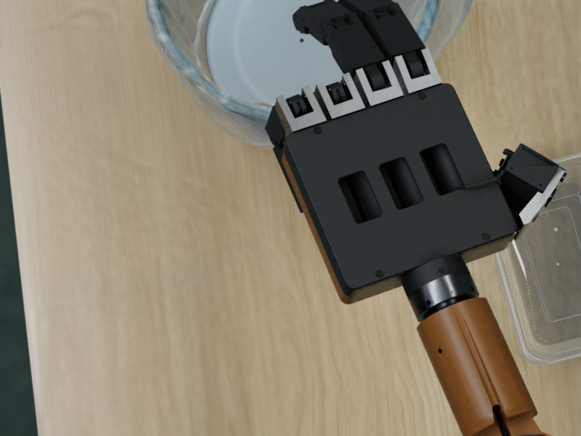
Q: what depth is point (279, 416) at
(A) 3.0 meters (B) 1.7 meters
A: B
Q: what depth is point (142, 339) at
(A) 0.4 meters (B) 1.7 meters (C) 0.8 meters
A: B
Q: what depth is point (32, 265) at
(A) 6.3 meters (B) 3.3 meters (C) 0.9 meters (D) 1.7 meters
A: D
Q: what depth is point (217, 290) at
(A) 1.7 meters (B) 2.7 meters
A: A
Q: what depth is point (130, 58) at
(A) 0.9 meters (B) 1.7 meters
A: B
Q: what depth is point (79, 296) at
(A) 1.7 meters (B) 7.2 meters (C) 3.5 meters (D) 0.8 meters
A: A
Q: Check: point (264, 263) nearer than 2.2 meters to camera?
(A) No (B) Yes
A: B
